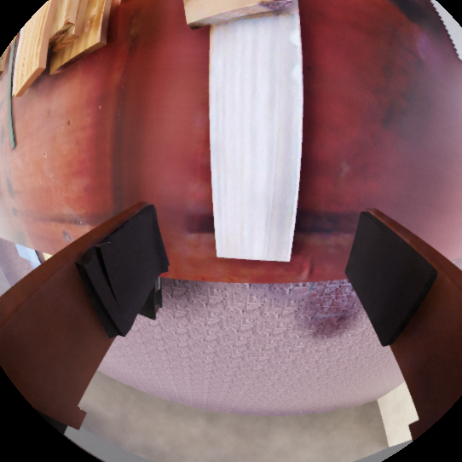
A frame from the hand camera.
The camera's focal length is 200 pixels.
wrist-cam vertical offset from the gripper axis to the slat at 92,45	up by 0.107 m
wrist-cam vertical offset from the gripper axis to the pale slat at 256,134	up by 0.035 m
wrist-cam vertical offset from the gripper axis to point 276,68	up by 0.068 m
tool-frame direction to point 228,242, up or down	down
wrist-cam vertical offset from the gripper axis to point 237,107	up by 0.048 m
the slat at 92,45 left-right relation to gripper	left
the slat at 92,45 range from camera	0.066 m
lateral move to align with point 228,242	left by 0.015 m
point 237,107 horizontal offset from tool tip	left by 0.010 m
